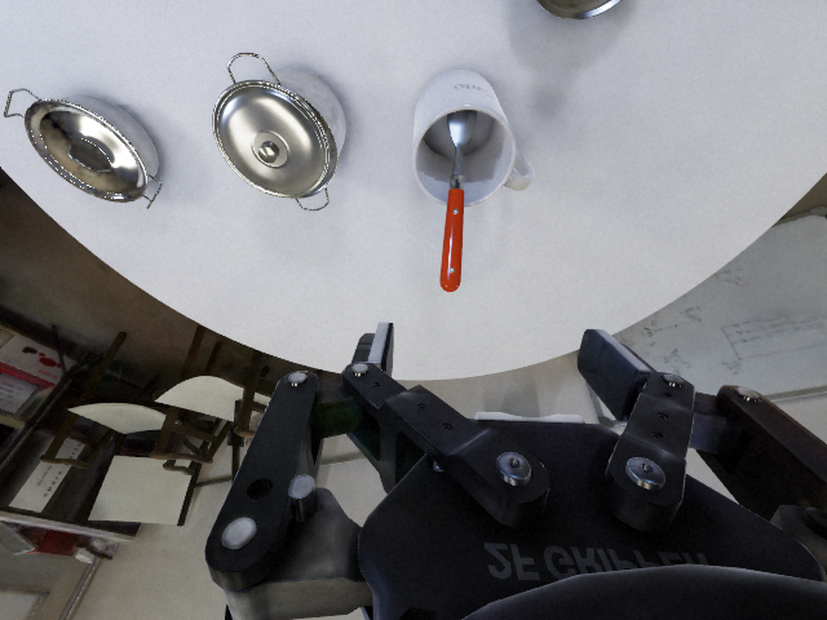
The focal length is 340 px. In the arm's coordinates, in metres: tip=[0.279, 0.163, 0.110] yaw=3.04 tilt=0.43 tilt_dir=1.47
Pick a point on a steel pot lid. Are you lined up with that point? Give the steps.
Steel pot lid: at (58, 129)
Where the gripper would land: (457, 160)
Gap right in the picture ~ -0.371 m
Gap up in the picture ~ 0.000 m
Picture right, in the arm's axes = (cos(yaw), sin(yaw)) = (cos(3.04), sin(3.04)) = (-0.995, 0.101)
Picture up, in the arm's axes = (-sin(yaw), cos(yaw)) = (-0.101, -0.995)
Move = gap right * picture right + gap up * picture up = -0.371 * (-0.995, 0.101) + 0.000 * (-0.101, -0.995) = (0.369, -0.037) m
New position = tip + move = (0.279, 0.163) + (0.369, -0.037) = (0.648, 0.126) m
Distance to move = sqrt(0.369**2 + (-0.037)**2) = 0.371 m
Lined up (within 0.02 m)? 0.371 >= 0.02, so no
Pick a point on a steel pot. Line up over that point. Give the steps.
Steel pot: at (104, 109)
Where the gripper would land: (457, 160)
Gap right in the picture ~ -0.331 m
Gap up in the picture ~ 0.013 m
Picture right, in the arm's axes = (cos(yaw), sin(yaw)) = (cos(3.04), sin(3.04)) = (-0.995, 0.101)
Picture up, in the arm's axes = (-sin(yaw), cos(yaw)) = (-0.101, -0.995)
Move = gap right * picture right + gap up * picture up = -0.331 * (-0.995, 0.101) + 0.013 * (-0.101, -0.995) = (0.328, -0.046) m
New position = tip + move = (0.279, 0.163) + (0.328, -0.046) = (0.607, 0.117) m
Distance to move = sqrt(0.328**2 + (-0.046)**2) = 0.331 m
Already lined up (within 0.02 m)? 0.331 >= 0.02, so no
